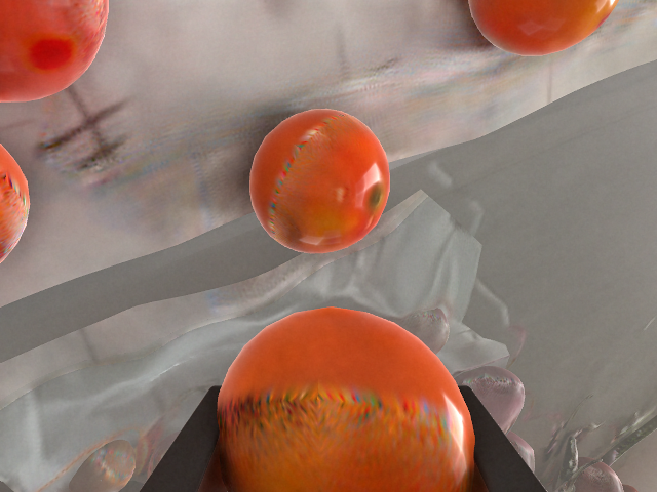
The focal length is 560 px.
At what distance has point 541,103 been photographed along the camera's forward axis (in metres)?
0.230

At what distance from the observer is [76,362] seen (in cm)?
18.1

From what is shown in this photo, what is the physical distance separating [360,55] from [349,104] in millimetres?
17

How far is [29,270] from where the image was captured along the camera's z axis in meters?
0.167

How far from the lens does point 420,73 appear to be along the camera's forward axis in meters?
0.203

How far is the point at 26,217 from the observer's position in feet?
0.456

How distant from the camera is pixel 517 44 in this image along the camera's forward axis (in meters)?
0.185

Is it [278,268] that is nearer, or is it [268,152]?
[268,152]

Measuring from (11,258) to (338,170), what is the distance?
0.099 m

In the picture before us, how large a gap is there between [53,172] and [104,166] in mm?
14

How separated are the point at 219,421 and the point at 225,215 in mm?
100

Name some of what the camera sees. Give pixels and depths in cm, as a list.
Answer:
- orange tomato (299, 189): 15.9 cm

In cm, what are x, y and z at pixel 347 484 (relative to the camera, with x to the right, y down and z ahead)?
(0.3, 3.9, 9.1)

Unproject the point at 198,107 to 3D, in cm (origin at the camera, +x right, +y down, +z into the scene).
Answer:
(-4.1, -4.3, 17.4)

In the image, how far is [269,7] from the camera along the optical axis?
169 mm

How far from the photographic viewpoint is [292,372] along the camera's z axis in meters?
0.099

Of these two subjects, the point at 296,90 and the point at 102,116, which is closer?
the point at 102,116

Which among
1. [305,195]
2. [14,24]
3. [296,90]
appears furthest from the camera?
[296,90]
